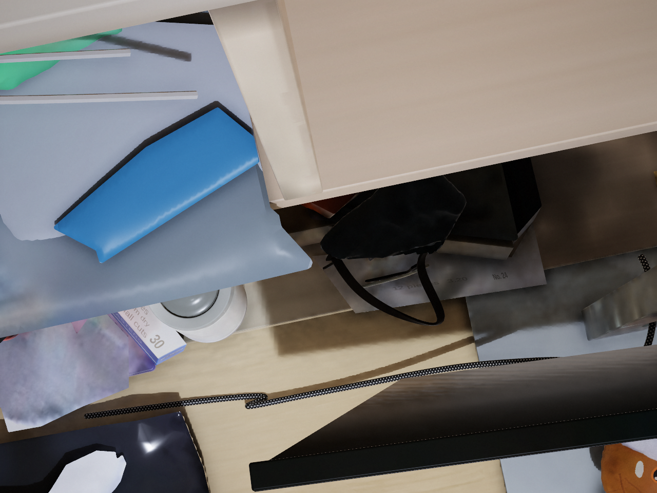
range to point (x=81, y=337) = 105.7 cm
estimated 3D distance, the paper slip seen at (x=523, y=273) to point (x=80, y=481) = 38.6 cm
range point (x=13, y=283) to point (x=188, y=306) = 36.3 cm
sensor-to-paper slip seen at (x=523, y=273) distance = 105.7 cm
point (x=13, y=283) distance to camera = 58.9 cm
